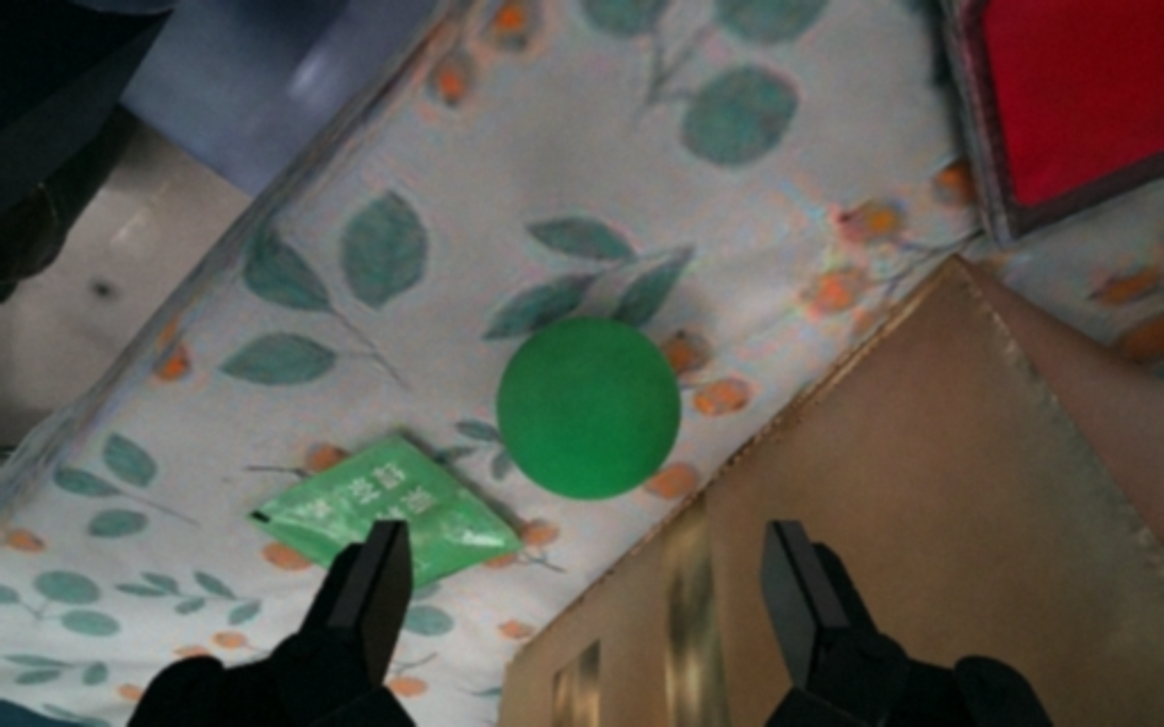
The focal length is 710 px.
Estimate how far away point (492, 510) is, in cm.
32.2
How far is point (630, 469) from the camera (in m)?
0.222
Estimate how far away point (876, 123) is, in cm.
20.7
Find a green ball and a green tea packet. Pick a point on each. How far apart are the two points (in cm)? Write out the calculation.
Green ball: pixel (594, 403), depth ~ 21.3 cm
Green tea packet: pixel (460, 541), depth ~ 33.5 cm
Offset in the image plane ~ 9.4 cm
Depth offset = 33.5 - 21.3 = 12.2 cm
Straight-line distance = sqrt(offset in the image plane**2 + depth offset**2) = sqrt(9.4**2 + 12.2**2) = 15.4 cm
